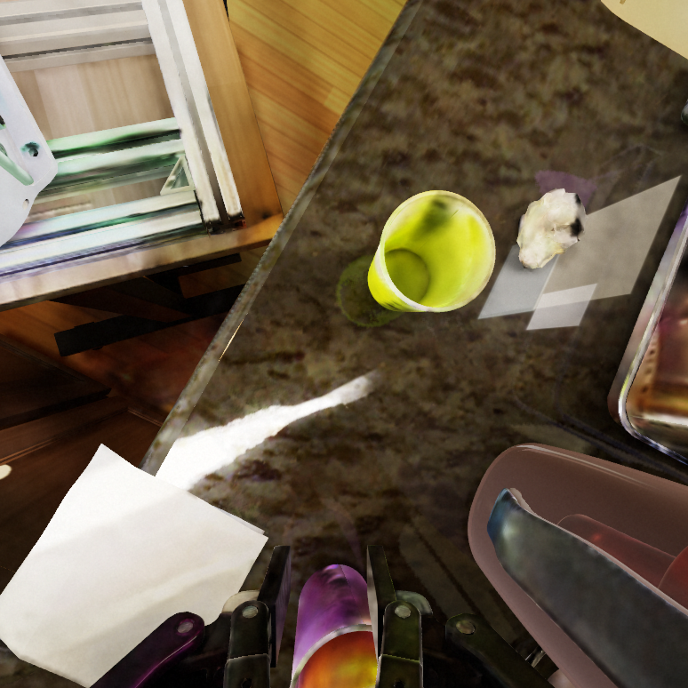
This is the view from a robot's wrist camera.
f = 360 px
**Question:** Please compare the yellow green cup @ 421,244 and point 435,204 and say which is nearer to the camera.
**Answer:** Point 435,204 sits closer.

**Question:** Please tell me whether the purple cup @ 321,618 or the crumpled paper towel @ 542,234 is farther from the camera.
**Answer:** The crumpled paper towel is the more distant one.

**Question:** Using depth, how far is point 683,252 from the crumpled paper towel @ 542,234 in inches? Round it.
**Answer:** I'd say 5 inches.

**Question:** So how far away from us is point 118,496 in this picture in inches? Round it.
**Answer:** Around 11 inches.

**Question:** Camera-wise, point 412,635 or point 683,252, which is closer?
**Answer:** That's point 412,635.

